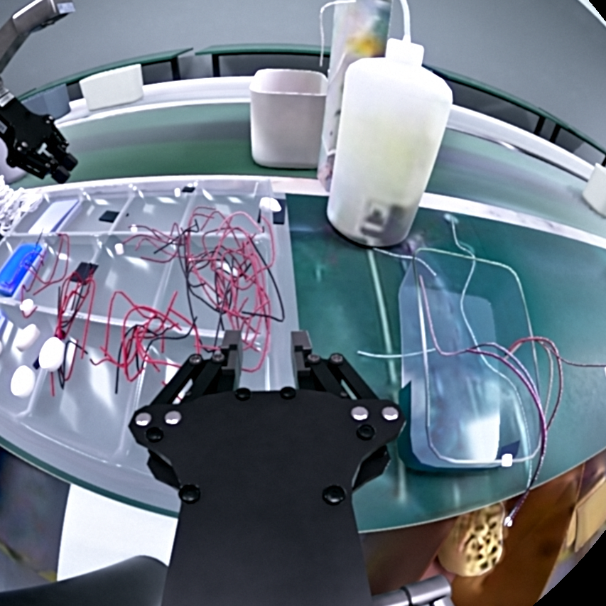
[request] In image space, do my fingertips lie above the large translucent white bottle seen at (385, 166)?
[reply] no
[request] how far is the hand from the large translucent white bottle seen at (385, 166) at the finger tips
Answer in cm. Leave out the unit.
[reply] 17.5
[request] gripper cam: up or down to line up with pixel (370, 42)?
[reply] up
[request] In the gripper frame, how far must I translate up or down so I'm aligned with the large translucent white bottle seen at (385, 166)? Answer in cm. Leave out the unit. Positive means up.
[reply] 9.7
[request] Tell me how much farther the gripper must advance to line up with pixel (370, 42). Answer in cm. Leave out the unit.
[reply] 14.9
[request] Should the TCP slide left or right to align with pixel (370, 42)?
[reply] right
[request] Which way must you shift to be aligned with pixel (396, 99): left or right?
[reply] right
